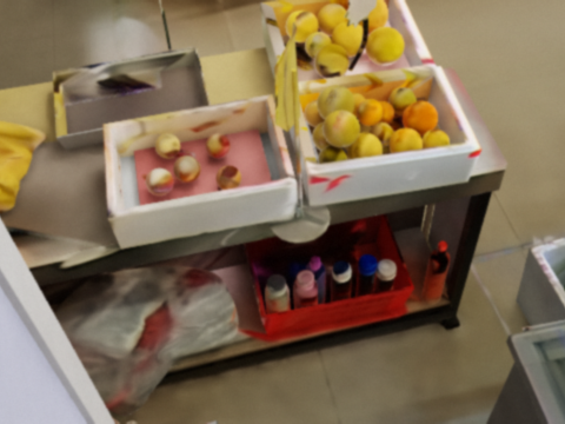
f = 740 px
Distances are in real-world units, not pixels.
The distance separating the spot at [381, 397] and the spot at [303, 106] is roughly 1.0 m.
The camera's distance to the spot at [148, 210] comes out to 1.6 m.
The camera is separated from the spot at [187, 352] by 2.2 m.
Measured from the camera, the closer of the spot at [296, 267] and the spot at [303, 106] is the spot at [303, 106].
